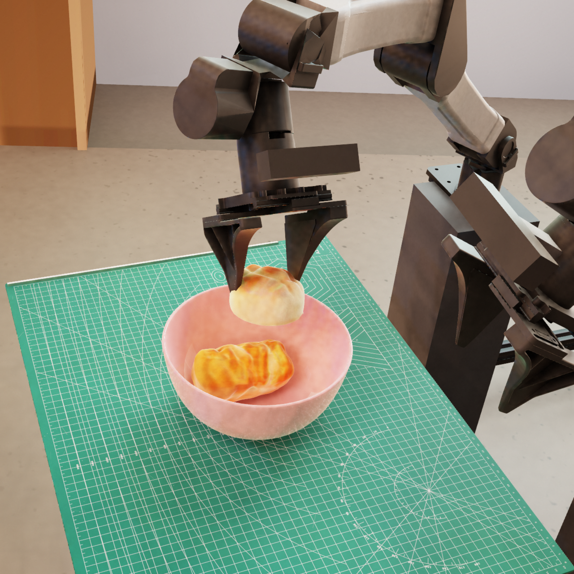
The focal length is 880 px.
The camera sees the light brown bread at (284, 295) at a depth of 34.4 inches.
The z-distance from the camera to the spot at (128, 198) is 105.6 inches.
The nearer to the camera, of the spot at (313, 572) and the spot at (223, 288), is the spot at (313, 572).
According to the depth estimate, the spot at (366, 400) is 39.8 inches from the camera.
